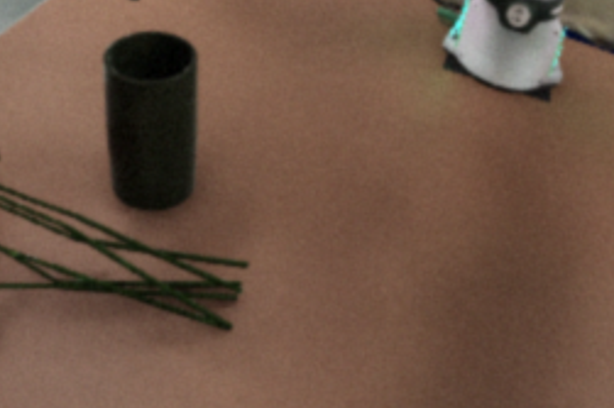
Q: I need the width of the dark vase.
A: 9.0 cm
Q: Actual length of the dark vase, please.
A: 18.4 cm
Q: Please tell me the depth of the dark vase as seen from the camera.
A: 69.0 cm
